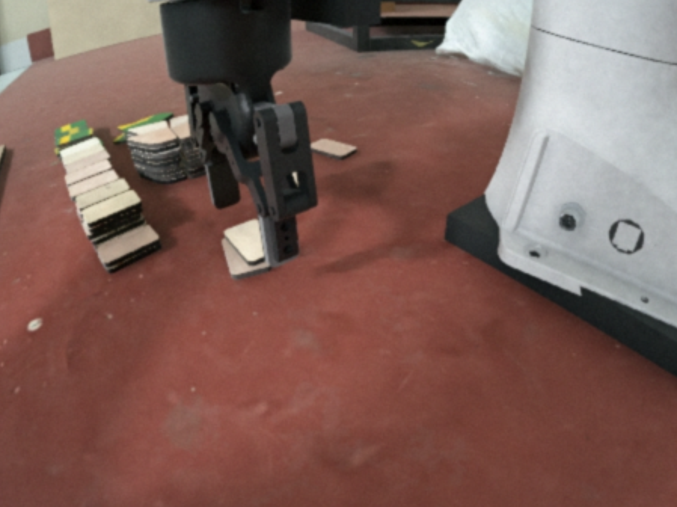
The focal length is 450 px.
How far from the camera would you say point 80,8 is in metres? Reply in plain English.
Relative to the camera, point 80,8 sits at a depth of 1.283 metres.
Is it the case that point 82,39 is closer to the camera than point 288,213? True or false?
false
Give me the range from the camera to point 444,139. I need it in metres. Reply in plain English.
In this image, the depth of point 444,139 is roughly 0.490 metres.
